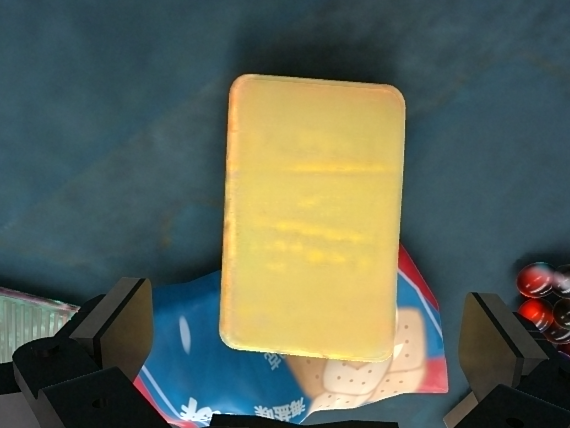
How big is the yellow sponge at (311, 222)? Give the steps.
Actual size ≈ 10.8 cm
Opposite edges: (305, 355), (318, 79)
Apparent size = √((318 - 305)² + (355 - 79)²) = 276 px
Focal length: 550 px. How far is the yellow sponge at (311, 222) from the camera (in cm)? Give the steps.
Depth = focal length × actual size / apparent size = 550 × 10.8 / 276 = 21.5 cm
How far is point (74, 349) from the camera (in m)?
0.106
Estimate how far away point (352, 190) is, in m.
0.212
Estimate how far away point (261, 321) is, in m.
0.219
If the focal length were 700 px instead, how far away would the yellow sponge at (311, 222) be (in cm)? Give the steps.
Depth = focal length × actual size / apparent size = 700 × 10.8 / 276 = 27.4 cm
